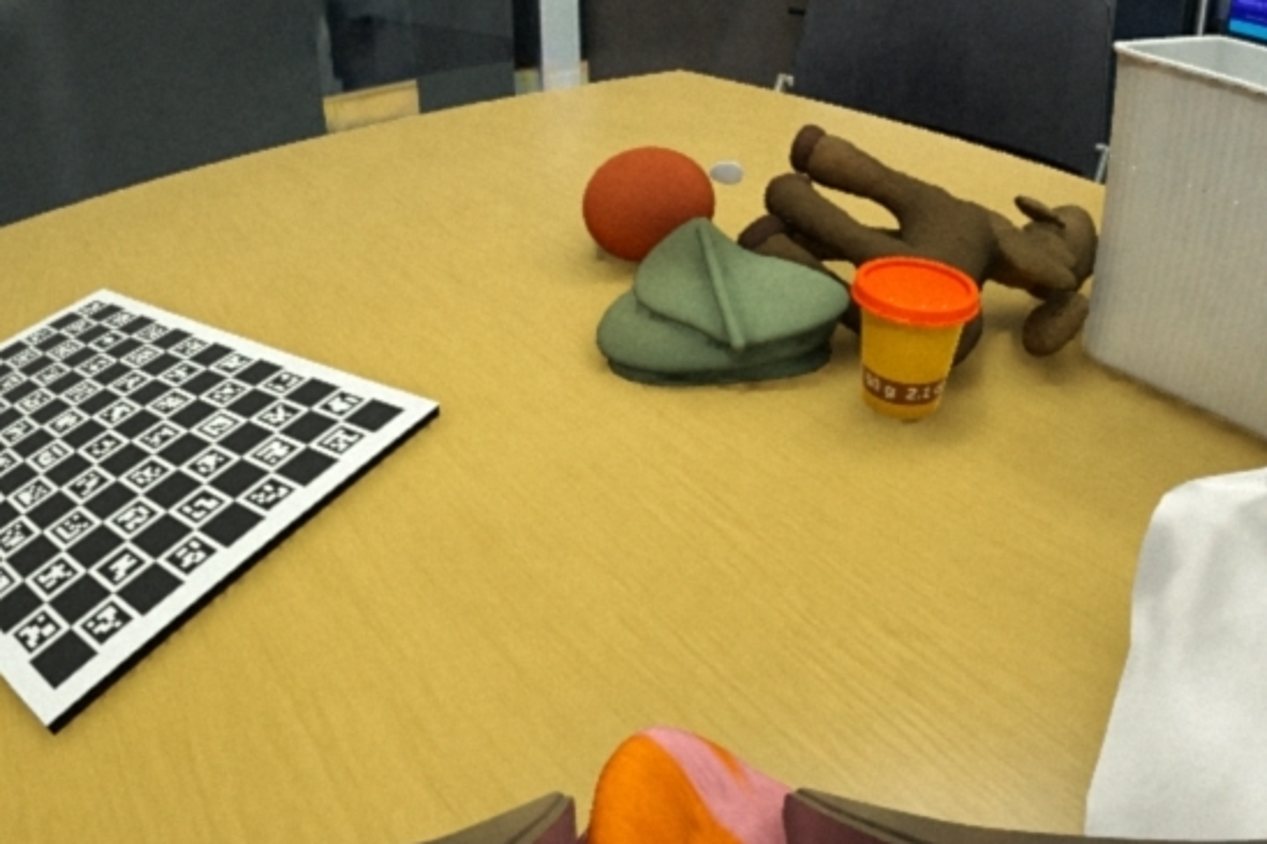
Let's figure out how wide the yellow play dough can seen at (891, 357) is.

Around 1.5in

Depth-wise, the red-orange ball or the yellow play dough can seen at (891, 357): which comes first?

The yellow play dough can

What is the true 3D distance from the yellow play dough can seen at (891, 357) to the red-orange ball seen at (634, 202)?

Around 7.5in

